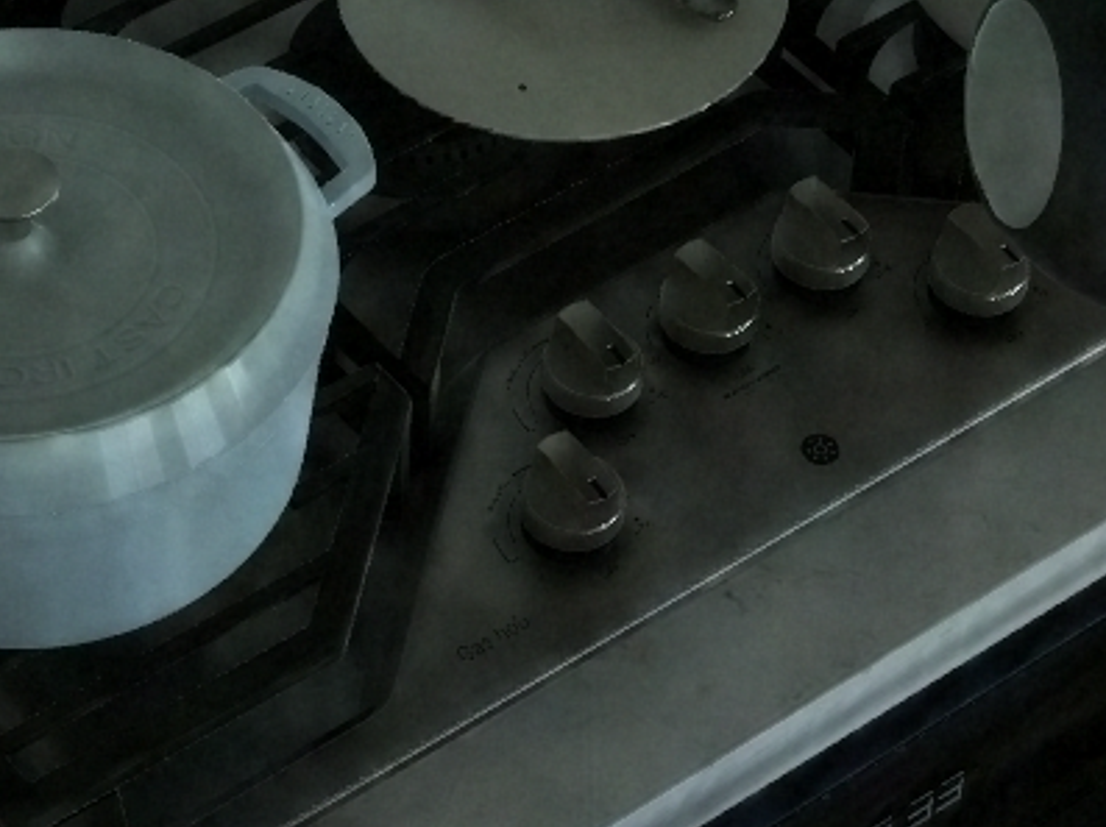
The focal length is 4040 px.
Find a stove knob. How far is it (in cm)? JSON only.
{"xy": [826, 257], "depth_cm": 170.3}
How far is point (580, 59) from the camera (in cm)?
176.1
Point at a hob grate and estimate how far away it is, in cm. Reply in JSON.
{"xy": [371, 471], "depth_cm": 160.7}
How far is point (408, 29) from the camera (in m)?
1.77
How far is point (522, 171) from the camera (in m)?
1.81
